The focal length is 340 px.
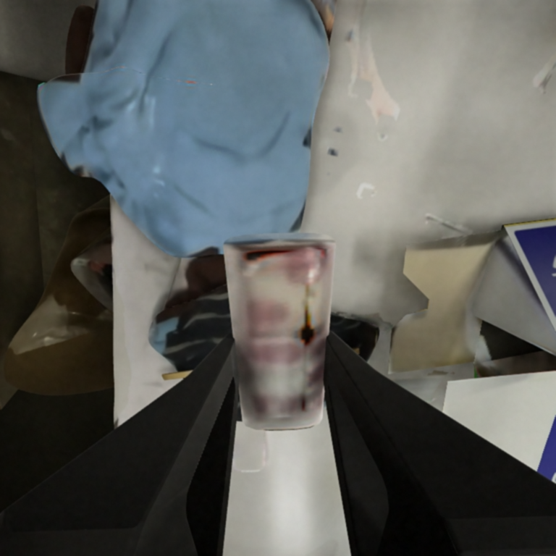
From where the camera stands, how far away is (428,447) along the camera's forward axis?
0.052 m

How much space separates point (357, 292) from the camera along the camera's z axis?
0.760ft

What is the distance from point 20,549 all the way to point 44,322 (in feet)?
2.879

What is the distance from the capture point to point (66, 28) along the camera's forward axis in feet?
1.981

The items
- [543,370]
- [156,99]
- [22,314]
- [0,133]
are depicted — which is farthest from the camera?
[22,314]

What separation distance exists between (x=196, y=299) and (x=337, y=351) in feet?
0.494

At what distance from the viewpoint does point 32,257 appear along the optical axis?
1014 mm

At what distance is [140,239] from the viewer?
210 mm

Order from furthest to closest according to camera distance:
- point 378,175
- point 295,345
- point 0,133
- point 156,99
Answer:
point 0,133
point 378,175
point 156,99
point 295,345

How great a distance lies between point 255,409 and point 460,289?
14.9cm

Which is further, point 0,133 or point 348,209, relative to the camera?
point 0,133

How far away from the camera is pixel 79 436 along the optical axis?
1530 millimetres

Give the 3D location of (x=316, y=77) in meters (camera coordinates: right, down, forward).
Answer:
(0.018, -0.094, 0.156)

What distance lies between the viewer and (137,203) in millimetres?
187

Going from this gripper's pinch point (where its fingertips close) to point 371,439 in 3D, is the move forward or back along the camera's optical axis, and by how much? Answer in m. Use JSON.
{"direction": "back", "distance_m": 0.053}

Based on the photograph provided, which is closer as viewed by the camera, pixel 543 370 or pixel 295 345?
pixel 295 345

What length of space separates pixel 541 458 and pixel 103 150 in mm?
286

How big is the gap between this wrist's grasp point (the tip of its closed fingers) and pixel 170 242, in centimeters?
11.4

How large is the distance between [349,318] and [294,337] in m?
0.150

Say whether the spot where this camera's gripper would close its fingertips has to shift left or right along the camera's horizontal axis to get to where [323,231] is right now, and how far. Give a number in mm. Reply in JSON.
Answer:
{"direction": "right", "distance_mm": 27}

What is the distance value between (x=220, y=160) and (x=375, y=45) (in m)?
0.092

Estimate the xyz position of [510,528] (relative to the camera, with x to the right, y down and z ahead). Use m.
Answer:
(0.027, 0.029, 0.038)

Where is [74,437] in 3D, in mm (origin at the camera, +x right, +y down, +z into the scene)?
(-929, 730, 1532)

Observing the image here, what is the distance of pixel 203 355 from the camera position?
0.834 ft

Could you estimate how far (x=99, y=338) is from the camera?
0.778 meters

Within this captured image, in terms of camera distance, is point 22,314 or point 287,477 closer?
point 287,477

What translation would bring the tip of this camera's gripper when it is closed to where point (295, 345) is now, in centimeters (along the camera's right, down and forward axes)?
(0.5, -0.3, -1.3)
